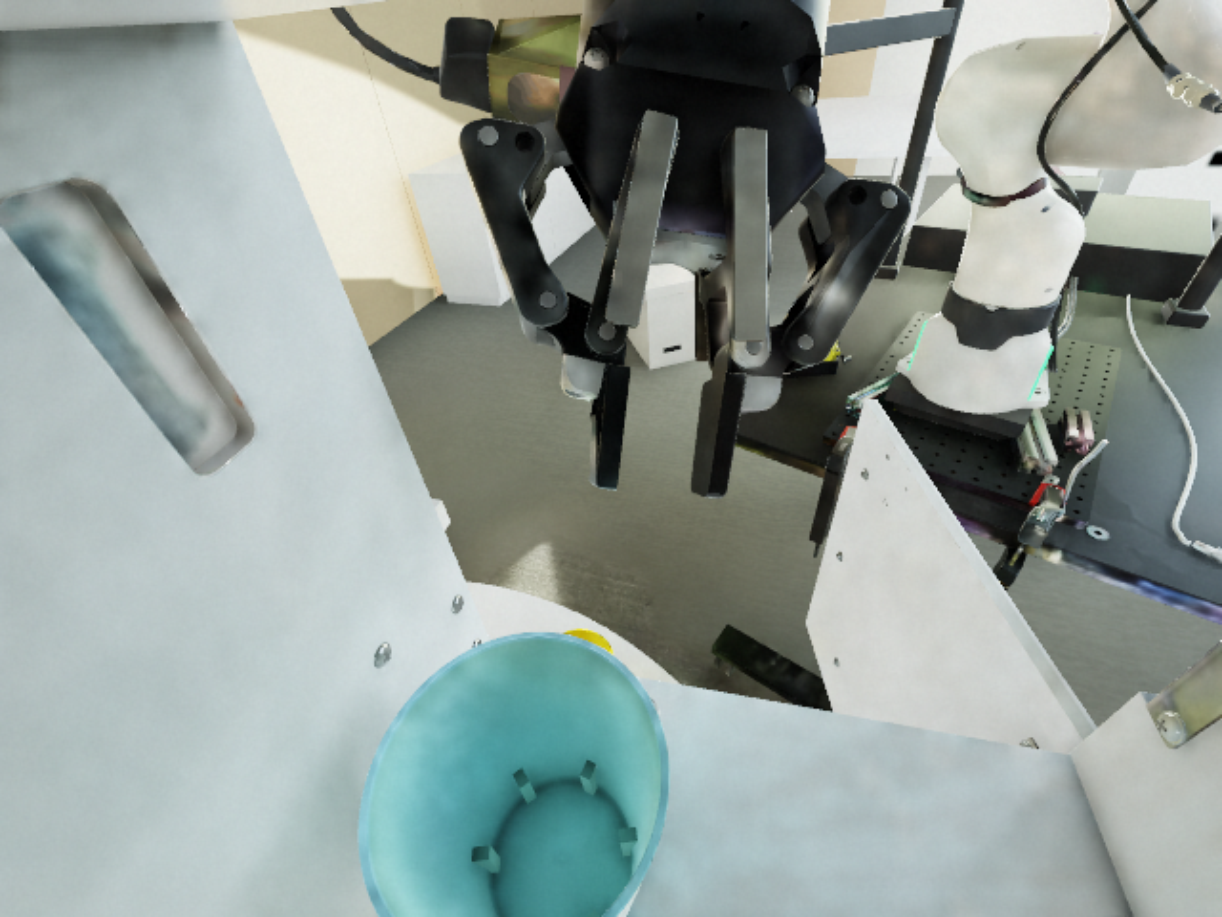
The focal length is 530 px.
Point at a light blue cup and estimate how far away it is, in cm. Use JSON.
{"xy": [505, 746], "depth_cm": 18.5}
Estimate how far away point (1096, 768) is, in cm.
18.7
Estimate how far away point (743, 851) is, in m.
0.19
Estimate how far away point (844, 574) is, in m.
0.45
